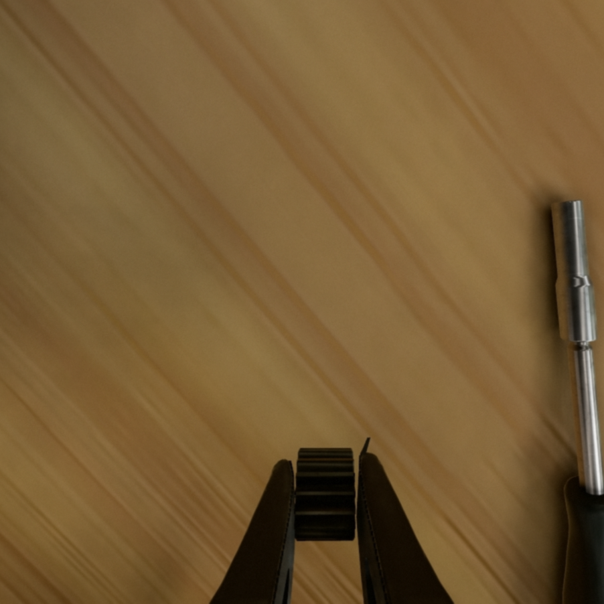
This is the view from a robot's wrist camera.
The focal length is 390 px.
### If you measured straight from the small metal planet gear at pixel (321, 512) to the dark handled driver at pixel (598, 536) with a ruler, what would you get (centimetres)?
12.1 cm or so.

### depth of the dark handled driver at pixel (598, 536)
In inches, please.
Looks like 5.5 in.

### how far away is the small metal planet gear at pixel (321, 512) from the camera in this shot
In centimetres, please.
It's about 8.2 cm away.

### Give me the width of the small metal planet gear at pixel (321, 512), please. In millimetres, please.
Looks like 13 mm.

